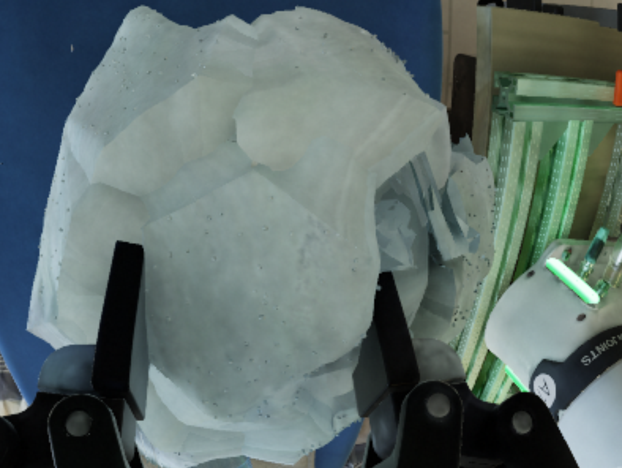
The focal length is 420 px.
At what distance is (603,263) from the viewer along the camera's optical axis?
42.7cm

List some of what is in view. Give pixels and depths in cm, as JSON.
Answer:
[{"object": "cloth", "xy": [251, 124], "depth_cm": 8.2}]

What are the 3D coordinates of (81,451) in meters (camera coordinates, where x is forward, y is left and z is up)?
(0.053, 0.034, -0.036)

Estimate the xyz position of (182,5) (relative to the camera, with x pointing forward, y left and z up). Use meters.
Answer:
(0.189, 0.063, 0.120)

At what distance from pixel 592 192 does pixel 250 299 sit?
0.519 metres

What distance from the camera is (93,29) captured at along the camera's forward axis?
0.598 ft

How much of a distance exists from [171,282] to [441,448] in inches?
2.47

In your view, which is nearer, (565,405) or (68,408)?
(68,408)

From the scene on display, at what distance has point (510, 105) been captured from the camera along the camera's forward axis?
33.6cm

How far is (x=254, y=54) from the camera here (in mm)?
90

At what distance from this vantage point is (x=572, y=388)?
31.5 centimetres

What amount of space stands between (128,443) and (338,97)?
0.080m

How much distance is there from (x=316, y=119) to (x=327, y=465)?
0.485 metres

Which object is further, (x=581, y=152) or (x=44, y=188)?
(x=581, y=152)

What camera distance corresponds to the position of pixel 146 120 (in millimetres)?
81

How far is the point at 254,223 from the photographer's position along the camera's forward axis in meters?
0.082

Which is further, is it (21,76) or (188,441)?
(21,76)

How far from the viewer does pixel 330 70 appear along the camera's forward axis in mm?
85
